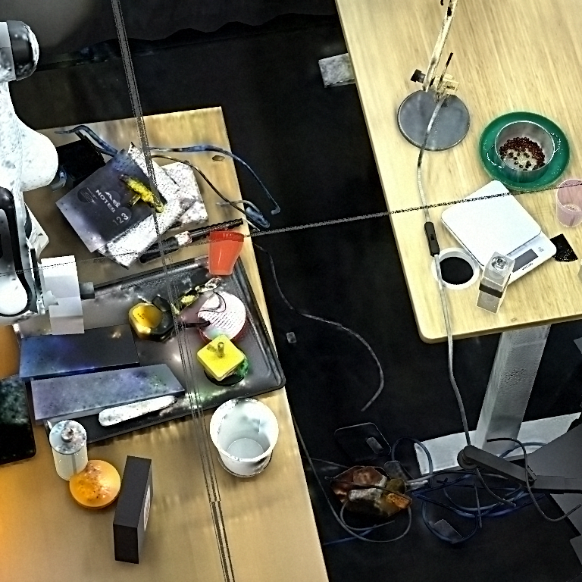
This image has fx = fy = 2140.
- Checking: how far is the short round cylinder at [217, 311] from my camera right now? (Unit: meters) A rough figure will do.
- 4.2 m.
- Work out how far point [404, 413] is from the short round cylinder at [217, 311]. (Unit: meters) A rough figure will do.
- 0.9 m.
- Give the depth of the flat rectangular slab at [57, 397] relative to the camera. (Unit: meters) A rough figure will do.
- 4.1 m.
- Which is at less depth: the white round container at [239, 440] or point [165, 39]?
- The white round container at [239, 440].
